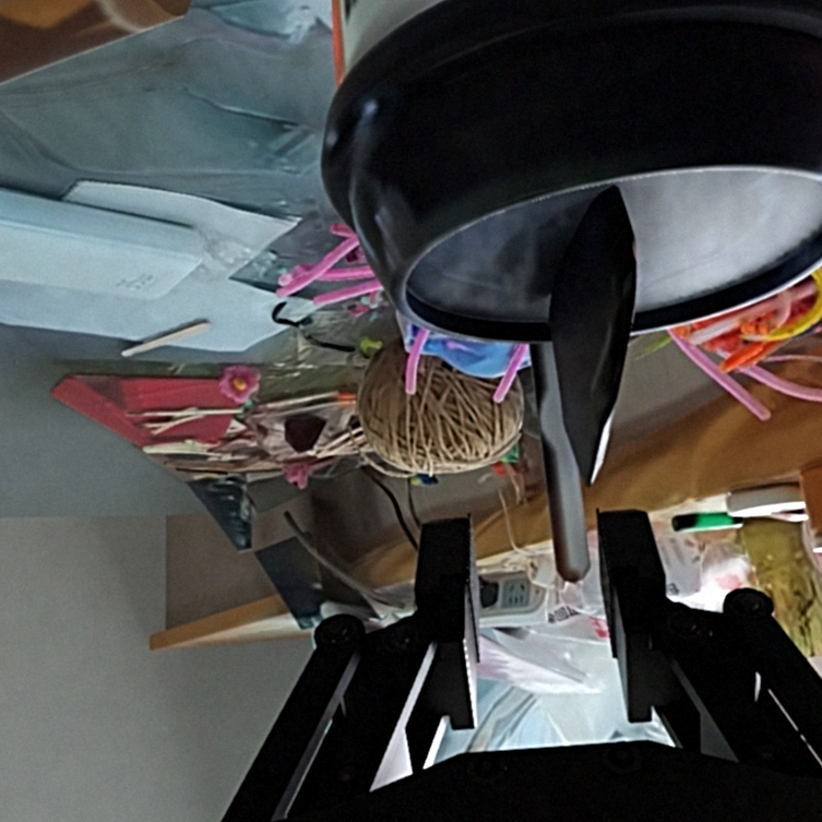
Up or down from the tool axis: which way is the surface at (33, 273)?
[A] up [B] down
[B]
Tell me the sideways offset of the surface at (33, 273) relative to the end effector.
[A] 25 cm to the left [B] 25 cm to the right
[A]
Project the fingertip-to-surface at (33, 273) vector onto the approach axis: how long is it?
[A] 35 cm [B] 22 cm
[A]
